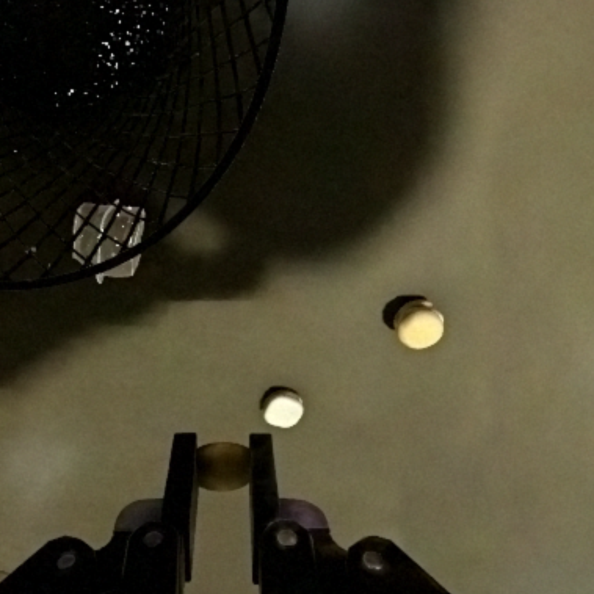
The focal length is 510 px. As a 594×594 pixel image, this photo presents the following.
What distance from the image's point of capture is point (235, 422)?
0.341 meters

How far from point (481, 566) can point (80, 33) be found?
503mm

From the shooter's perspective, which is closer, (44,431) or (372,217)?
(372,217)

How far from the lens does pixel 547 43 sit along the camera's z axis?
0.237 m

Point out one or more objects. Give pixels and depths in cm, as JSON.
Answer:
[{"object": "rounded disc", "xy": [215, 456], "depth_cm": 15.0}, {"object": "round tan disc", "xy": [417, 326], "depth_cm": 28.1}, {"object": "small rounded food", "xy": [292, 412], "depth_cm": 32.1}]

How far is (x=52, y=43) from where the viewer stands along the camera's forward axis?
206 millimetres

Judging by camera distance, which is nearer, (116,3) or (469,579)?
(116,3)

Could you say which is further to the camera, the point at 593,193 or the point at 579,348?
the point at 579,348

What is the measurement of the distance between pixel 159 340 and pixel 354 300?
11.7 centimetres

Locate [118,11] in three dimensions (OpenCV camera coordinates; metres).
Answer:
(-0.073, -0.116, 0.201)

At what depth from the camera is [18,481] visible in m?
0.349

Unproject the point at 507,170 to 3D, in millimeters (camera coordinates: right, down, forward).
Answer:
(101, -62, 267)

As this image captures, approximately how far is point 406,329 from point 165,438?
0.178 meters

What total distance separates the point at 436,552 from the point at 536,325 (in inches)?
9.37

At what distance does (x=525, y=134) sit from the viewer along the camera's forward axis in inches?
10.17

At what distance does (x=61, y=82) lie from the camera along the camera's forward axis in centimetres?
21.1

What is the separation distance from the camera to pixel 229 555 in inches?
16.76

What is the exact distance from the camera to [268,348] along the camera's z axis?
0.310 metres
